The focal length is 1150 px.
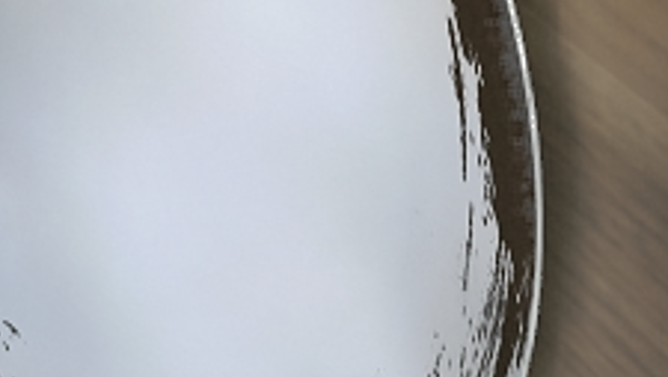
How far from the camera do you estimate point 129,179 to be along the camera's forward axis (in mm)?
294

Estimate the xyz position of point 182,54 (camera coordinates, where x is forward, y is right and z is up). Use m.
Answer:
(0.265, -0.035, 0.031)

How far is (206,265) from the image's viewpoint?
28.3 cm

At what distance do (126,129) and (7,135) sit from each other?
0.06 meters

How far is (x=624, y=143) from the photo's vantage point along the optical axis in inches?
7.75

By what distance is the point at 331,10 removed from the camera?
9.04 inches

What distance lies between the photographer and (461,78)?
0.21 metres

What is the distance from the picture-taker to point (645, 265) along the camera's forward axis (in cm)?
20.2

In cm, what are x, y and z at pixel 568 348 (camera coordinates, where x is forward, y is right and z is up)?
(21.9, 4.4, -3.0)

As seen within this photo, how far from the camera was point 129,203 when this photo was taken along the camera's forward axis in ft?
0.97

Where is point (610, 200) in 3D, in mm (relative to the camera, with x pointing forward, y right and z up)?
(202, 49, -2)

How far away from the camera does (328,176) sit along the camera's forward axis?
245 millimetres

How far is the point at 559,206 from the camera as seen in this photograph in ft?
0.69
